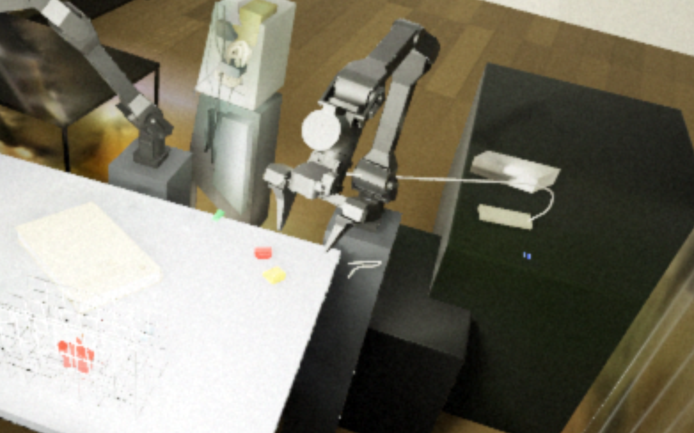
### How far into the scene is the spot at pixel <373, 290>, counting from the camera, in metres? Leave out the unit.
1.49

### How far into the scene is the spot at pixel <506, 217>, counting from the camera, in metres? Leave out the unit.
1.86

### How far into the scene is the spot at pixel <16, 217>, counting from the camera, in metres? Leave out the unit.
1.27

